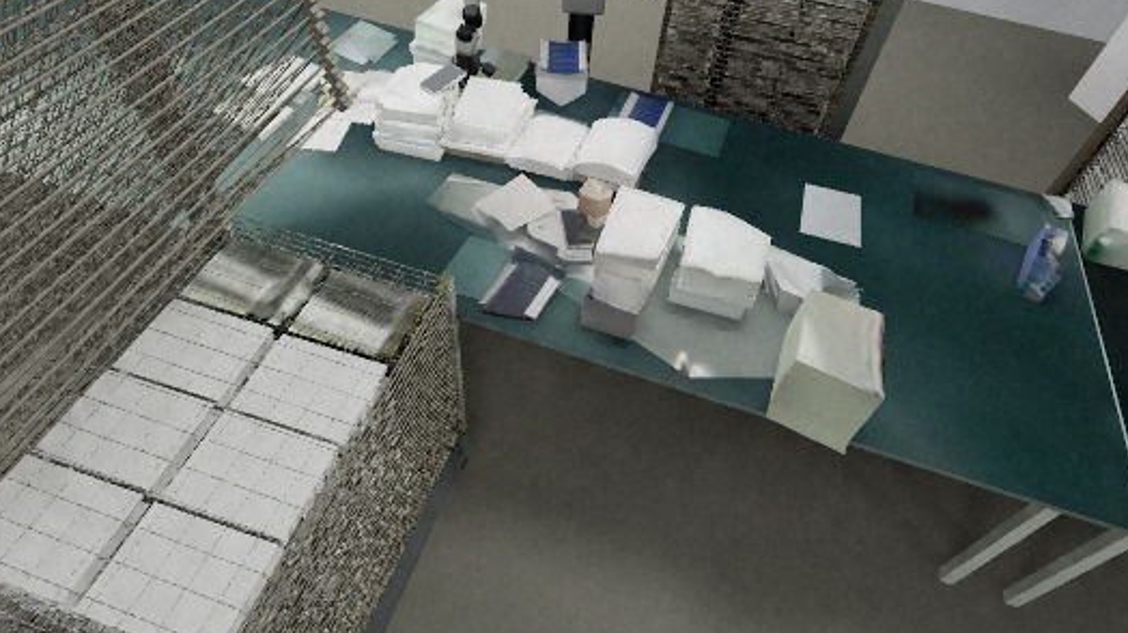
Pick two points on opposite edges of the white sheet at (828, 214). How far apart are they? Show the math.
Actual size ≈ 18.3 cm
Edge pixels: (803, 208), (860, 222)
Apparent size = √((860 - 803)² + (222 - 208)²) = 59 px
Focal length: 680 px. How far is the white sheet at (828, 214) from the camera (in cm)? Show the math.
Depth = focal length · actual size / apparent size = 680 · 18.3 / 59 = 210.9 cm
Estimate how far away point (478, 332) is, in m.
2.644
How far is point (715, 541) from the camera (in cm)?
218.2
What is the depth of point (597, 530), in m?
2.171
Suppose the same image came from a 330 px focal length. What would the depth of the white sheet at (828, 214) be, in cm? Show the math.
Depth = focal length · actual size / apparent size = 330 · 18.3 / 59 = 102.4 cm
